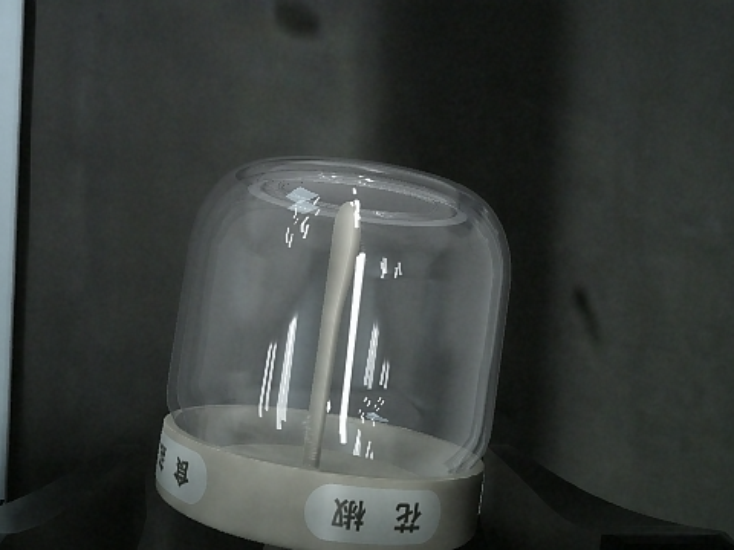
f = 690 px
> Where along the depth axis is pixel (x=152, y=19), counting from the camera?
A) 18.9 cm B) 11.0 cm
A
> Estimate the real-world distance between pixel (x=156, y=275) and the clear lidded container near (x=363, y=292).
A) 8.1 cm B) 4.6 cm C) 2.6 cm
A
> Is the clear lidded container near (x=363, y=292) in front of pixel (x=375, y=9), as seen from the camera?
A) Yes B) No
A
> Does pixel (x=156, y=275) appear closer to the camera than pixel (x=470, y=63) in this picture?
A) Yes B) No
A
> What's the z-distance of pixel (x=629, y=115) from the camera?
A) 28.6 cm B) 57.8 cm C) 14.1 cm
A
> Estimate the camera's range to pixel (x=363, y=77).
A) 10.2 cm B) 22.3 cm
B
> How far is pixel (x=470, y=63) to pixel (x=714, y=121)?
A) 53.3 cm B) 105.7 cm C) 13.6 cm D) 26.9 cm
C
> Distance of pixel (x=714, y=121) from the lens?
A) 58.6 cm B) 31.3 cm C) 109.7 cm
B
